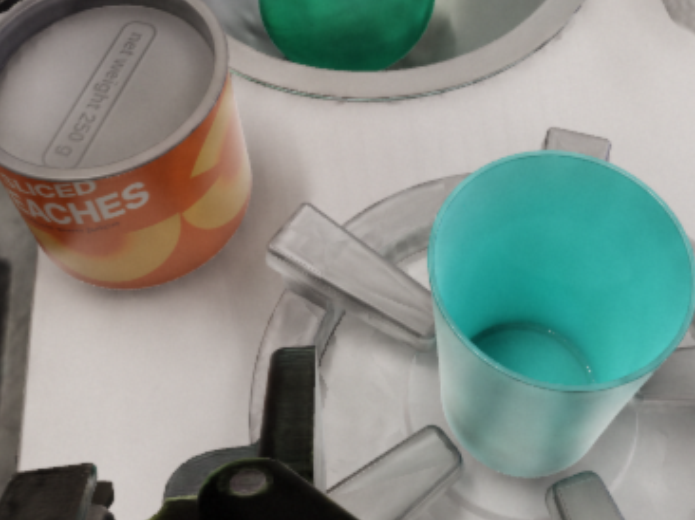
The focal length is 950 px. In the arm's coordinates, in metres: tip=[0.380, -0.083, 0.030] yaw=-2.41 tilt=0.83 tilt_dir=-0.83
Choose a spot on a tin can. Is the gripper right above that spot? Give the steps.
Tin can: pixel (169, 240)
Where the gripper would land: (501, 453)
Gap right in the image ≈ -0.077 m
Gap up in the image ≈ 0.061 m
Image right, in the arm's axes = (cos(yaw), sin(yaw)) = (cos(-2.41), sin(-2.41)) = (-0.744, -0.668)
Image up, in the arm's axes = (-sin(yaw), cos(yaw)) = (0.668, -0.744)
Move = gap right × image right + gap up × image up = -0.077 × (-0.744, -0.668) + 0.061 × (0.668, -0.744) = (0.098, 0.006) m
Goal = tip + move = (0.380, -0.083) + (0.098, 0.006) = (0.478, -0.077) m
Length of the move = √(0.098² + 0.006²) = 0.098 m
Lined up (within 0.02 m)? 0.098 ≥ 0.02, so no
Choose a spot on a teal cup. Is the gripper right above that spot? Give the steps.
Teal cup: pixel (587, 323)
Where the gripper would land: (501, 453)
Gap right in the image ≈ 0.024 m
Gap up in the image ≈ 0.028 m
Image right, in the arm's axes = (cos(yaw), sin(yaw)) = (cos(-2.41), sin(-2.41)) = (-0.744, -0.668)
Image up, in the arm's axes = (-sin(yaw), cos(yaw)) = (0.668, -0.744)
Move = gap right × image right + gap up × image up = 0.024 × (-0.744, -0.668) + 0.028 × (0.668, -0.744) = (0.001, -0.037) m
Goal = tip + move = (0.380, -0.083) + (0.001, -0.037) = (0.381, -0.120) m
Length of the move = √(0.001² + (-0.037)²) = 0.037 m
Lined up (within 0.02 m)? 0.037 ≥ 0.02, so no
